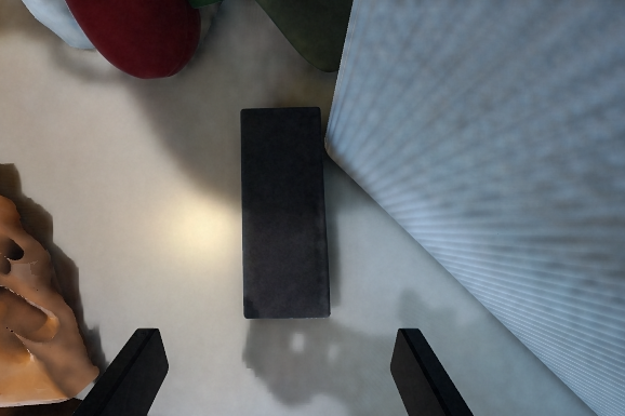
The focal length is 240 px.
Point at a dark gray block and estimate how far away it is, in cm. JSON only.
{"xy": [286, 161], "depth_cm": 13.9}
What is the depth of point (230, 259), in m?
0.164
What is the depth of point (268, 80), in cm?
17.4
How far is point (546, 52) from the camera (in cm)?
4.0
